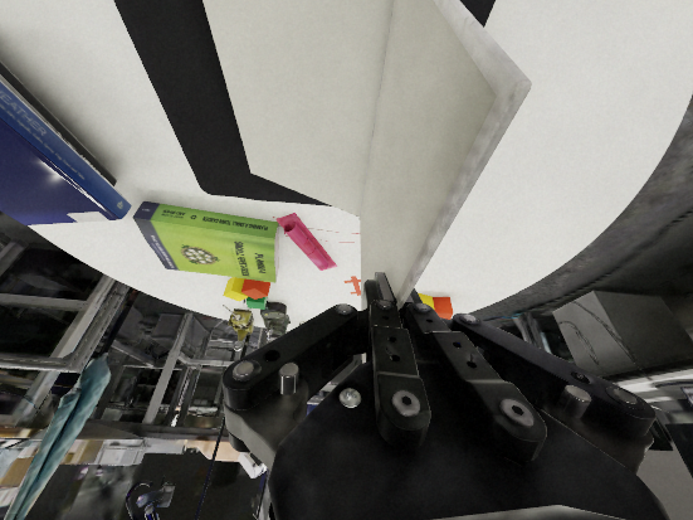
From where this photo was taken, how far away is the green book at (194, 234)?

About 487 millimeters.

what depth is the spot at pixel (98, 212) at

About 380 millimeters.

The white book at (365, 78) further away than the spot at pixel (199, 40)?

No.

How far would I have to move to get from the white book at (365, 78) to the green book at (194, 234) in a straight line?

About 425 millimeters.

